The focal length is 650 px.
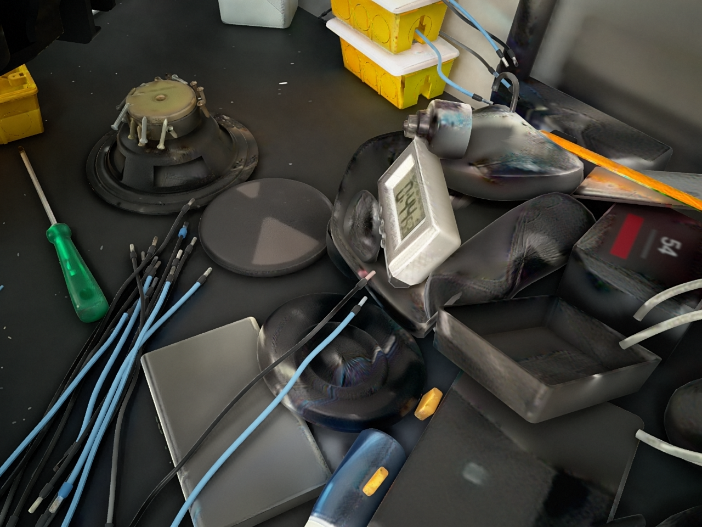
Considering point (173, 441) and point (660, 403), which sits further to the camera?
point (660, 403)

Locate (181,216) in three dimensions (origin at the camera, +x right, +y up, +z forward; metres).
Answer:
(-0.129, 0.036, 0.499)

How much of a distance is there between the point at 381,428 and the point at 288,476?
0.059m

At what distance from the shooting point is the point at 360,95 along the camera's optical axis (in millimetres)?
641

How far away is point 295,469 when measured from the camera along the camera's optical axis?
0.358 metres

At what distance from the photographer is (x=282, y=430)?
37.4 cm

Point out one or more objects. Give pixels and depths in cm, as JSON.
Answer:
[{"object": "blue wire", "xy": [76, 381], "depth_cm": 39.8}, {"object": "black open tray", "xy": [561, 367], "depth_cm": 38.9}, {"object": "shiny grey teardrop", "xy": [510, 161], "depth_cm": 46.2}, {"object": "digital clock", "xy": [421, 219], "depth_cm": 42.4}, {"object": "dark grey disc", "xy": [261, 237], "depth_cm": 48.9}]

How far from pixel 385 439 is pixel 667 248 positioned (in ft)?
0.730

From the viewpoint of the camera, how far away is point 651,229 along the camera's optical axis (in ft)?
1.420

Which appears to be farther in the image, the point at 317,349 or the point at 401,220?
the point at 401,220

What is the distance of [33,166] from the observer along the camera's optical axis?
557 mm

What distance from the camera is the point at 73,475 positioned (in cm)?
35.7

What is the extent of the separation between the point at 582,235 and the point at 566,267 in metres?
0.028

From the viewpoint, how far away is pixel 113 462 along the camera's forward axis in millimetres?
363

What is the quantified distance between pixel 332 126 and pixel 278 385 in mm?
295

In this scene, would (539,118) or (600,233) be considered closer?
(600,233)

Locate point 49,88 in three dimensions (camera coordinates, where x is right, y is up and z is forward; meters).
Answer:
(-0.295, 0.171, 0.641)

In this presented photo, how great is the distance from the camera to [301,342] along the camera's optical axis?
1.292ft
